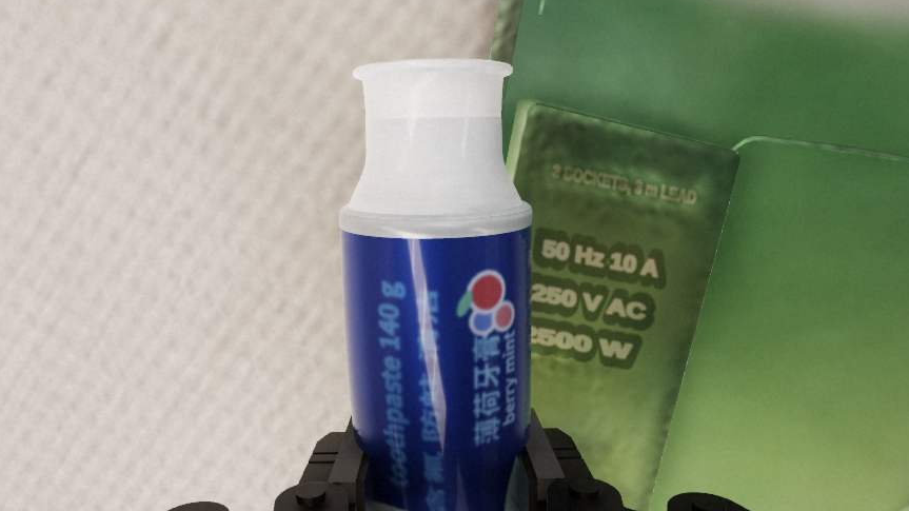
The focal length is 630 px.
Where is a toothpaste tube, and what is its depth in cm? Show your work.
Position in the image: (435, 394)
Endpoints: (345, 349), (530, 346)
Size in the image = sqrt((530 - 345)^2 + (349 - 346)^2) = 185 px
Physical size: about 3.5 cm
Distance = focal length * physical size / size in the image = 630 * 3.5 / 185 = 11.9 cm
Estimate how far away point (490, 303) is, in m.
0.111
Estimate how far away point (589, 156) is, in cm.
17.7
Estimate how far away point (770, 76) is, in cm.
20.6
